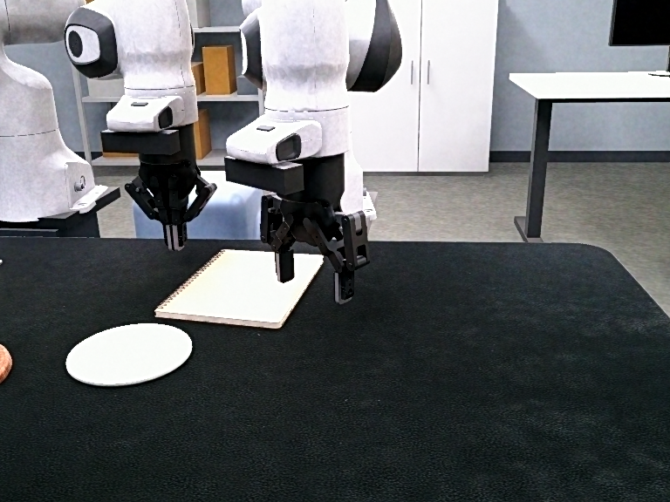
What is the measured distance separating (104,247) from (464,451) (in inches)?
26.79

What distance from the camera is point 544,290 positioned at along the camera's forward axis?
833 mm

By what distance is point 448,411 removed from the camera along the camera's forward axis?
0.591 metres

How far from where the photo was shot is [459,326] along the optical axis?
29.36 inches

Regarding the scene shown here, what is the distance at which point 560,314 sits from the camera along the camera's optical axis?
769 millimetres

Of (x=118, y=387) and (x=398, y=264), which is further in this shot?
(x=398, y=264)

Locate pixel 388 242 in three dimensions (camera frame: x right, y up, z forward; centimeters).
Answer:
(8.1, 1.3, 101.1)

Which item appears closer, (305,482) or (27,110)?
(305,482)

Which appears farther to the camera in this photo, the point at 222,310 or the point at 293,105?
the point at 222,310

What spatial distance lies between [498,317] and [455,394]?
6.89 inches

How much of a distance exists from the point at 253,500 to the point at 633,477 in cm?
28.6

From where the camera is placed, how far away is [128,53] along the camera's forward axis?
2.635 feet

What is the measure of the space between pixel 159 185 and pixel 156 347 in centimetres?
26.3

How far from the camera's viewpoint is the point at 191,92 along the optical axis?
2.759ft

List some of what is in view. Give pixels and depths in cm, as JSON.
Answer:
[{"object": "cream notebook", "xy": [222, 283], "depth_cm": 85.3}, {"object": "white round coaster", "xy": [111, 355], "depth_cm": 68.7}]

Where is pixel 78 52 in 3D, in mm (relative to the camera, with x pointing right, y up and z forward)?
(-321, 249, 838)

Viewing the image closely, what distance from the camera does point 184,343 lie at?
707 millimetres

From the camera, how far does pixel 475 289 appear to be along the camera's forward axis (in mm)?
840
